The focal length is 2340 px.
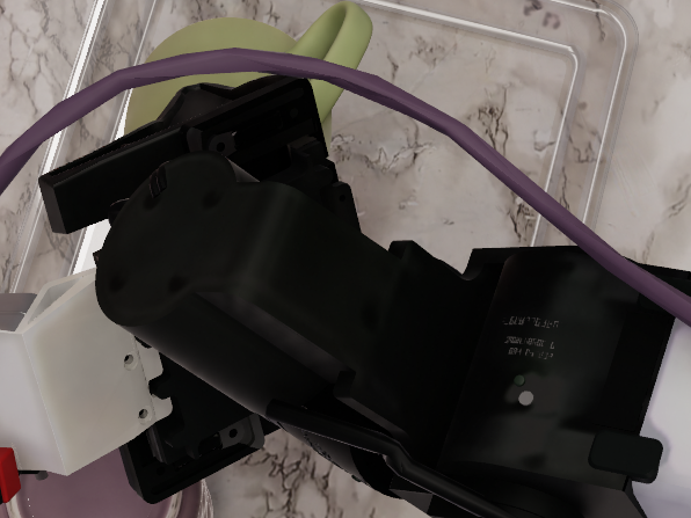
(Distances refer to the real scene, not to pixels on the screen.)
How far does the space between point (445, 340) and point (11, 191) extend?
0.42 metres

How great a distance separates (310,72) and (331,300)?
0.06 metres

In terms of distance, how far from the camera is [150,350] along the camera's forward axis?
2.536 feet

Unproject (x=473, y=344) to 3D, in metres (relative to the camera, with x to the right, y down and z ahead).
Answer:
(0.038, 0.025, 0.690)

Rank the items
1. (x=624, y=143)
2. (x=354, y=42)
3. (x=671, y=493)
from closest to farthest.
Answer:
(x=671, y=493), (x=354, y=42), (x=624, y=143)

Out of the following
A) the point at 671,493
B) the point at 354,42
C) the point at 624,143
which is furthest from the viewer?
the point at 624,143

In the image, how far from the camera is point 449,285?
684 millimetres

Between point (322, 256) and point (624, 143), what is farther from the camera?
point (624, 143)

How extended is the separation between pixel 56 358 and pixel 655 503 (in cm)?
21.0

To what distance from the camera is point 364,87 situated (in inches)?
25.28

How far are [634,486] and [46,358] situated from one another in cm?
20.6

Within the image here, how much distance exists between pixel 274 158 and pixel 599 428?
0.21 meters

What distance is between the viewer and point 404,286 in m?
0.67

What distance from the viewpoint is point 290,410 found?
66.9 centimetres

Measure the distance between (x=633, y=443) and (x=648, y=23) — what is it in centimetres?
49.5

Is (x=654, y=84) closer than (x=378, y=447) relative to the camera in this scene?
No

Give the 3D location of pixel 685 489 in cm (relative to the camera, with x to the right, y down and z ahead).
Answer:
(9.0, 6.1, 61.9)

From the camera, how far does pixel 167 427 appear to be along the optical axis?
0.79m

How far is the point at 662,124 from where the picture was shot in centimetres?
107.4

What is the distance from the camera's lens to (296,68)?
2.101ft

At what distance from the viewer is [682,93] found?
1.08m

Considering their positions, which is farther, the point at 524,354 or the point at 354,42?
the point at 354,42

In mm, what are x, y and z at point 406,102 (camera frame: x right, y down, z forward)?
(17, -43, 643)
